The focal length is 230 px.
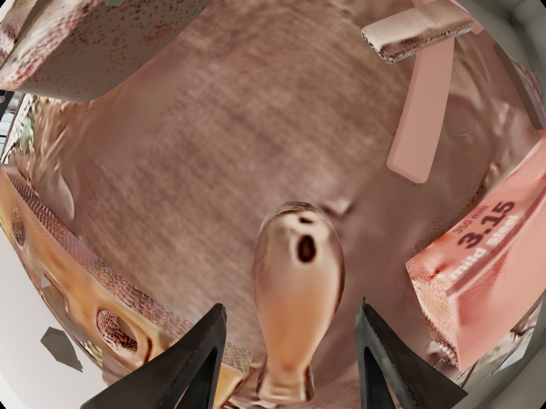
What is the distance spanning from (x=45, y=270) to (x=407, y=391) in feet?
0.72

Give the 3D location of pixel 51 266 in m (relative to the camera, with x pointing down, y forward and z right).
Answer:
(0.045, 0.108, -0.160)

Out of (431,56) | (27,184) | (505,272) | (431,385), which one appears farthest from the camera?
(27,184)

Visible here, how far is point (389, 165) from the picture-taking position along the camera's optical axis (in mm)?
97

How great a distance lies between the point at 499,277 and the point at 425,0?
0.535 ft

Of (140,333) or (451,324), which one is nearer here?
(451,324)

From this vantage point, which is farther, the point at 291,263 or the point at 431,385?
the point at 291,263

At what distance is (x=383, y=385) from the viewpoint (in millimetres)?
67

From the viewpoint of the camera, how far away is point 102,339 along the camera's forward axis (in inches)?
4.21

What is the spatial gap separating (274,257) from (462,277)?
79 millimetres

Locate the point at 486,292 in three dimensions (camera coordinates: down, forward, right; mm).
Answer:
(37, 64, 91)

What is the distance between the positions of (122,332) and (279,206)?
14.3cm

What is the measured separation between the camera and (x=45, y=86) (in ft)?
0.24

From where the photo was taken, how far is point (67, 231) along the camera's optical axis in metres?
0.12

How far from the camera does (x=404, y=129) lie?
3.62 inches

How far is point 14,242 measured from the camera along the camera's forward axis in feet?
0.38

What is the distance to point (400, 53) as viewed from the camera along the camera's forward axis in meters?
0.09

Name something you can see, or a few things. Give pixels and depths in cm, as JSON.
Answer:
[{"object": "long red carton", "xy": [464, 305], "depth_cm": 6.5}, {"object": "small rectangular bar", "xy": [415, 35], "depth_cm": 8.0}, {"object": "long orange-brown bar", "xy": [34, 242], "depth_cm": 11.0}, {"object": "flat pinkish-brown strip", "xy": [428, 75], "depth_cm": 8.8}]
